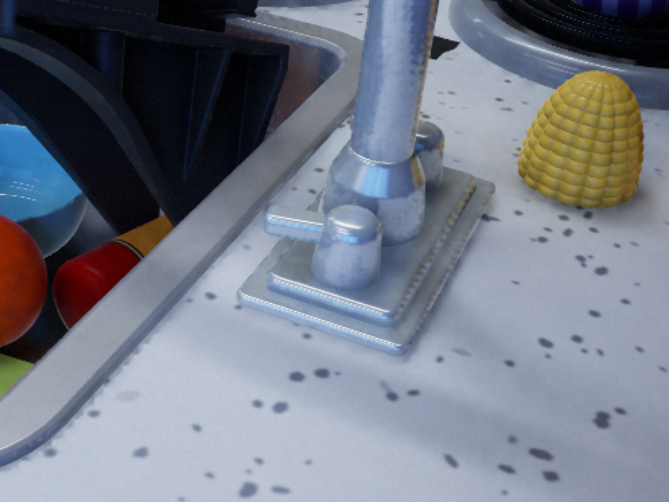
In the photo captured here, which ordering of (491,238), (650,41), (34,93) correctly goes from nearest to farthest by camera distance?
(491,238) → (34,93) → (650,41)

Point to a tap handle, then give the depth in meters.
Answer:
[356,257], 0.255 meters

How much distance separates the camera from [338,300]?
25.7 centimetres

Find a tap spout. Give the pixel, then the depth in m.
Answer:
(395, 73), 0.257 m

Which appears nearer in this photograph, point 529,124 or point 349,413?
point 349,413

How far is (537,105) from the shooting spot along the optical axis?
381 mm

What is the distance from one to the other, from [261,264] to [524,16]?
19.5 cm

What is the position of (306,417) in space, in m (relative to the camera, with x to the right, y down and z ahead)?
(-0.006, 0.037, 0.231)

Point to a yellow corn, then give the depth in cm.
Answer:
(590, 109), 31.1 cm

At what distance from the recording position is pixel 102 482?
0.684 ft

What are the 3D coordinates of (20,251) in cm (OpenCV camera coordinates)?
(-10.3, 0.0, 33.7)

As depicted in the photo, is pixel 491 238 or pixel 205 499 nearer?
pixel 205 499

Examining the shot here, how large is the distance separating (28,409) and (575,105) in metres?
0.18

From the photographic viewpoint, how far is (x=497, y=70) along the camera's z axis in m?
0.40

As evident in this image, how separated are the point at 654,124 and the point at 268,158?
149mm

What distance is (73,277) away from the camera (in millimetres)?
345

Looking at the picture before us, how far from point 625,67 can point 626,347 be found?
0.16 m

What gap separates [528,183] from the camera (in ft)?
1.07

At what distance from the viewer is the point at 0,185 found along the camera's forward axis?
1.410 ft

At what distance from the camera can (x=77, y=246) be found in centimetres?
41.3
